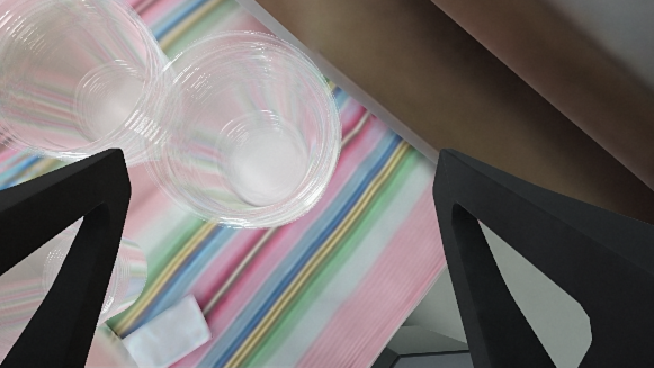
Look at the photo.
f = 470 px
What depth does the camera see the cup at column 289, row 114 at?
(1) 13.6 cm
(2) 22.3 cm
2
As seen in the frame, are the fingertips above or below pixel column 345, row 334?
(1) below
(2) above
2
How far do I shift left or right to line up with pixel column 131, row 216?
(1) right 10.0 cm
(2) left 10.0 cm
2
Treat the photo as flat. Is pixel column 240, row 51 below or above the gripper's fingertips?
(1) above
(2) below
1
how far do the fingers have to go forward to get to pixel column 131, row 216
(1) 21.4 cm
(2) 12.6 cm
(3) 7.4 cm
2
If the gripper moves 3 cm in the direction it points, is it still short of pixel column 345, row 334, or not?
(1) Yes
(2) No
1
